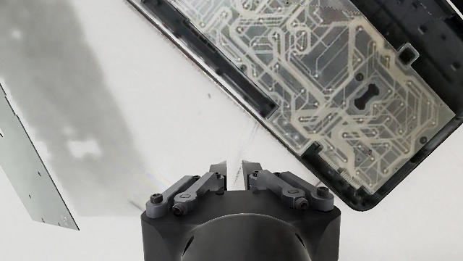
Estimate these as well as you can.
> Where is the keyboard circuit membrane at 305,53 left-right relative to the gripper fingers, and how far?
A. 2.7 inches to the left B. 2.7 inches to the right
B
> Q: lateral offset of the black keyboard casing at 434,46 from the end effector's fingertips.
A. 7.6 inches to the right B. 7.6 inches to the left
A
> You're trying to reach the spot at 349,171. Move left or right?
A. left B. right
B
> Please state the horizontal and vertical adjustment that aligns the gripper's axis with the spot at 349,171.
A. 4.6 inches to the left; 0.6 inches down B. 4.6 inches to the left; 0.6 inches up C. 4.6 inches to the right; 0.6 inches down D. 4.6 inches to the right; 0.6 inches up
C
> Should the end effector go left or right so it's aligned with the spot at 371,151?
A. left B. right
B
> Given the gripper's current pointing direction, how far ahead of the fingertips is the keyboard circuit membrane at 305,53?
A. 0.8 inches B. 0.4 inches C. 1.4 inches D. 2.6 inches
A
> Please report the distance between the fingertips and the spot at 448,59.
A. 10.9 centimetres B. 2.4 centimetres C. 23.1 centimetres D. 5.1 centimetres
C
